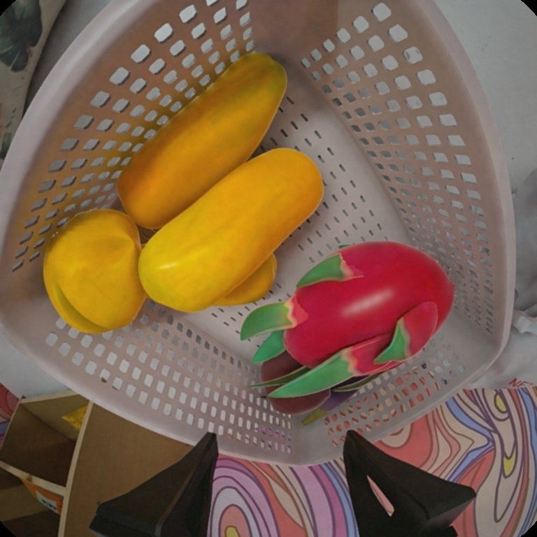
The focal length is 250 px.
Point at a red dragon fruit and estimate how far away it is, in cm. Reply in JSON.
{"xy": [398, 287], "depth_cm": 12.5}
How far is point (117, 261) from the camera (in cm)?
10.2
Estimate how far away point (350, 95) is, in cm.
14.4
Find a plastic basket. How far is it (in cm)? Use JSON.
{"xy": [479, 347], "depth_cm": 18.2}
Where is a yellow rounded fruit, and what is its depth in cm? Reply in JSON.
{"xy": [97, 301], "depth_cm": 9.9}
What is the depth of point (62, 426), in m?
0.32
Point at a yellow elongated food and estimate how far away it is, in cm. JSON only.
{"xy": [183, 273], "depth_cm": 10.1}
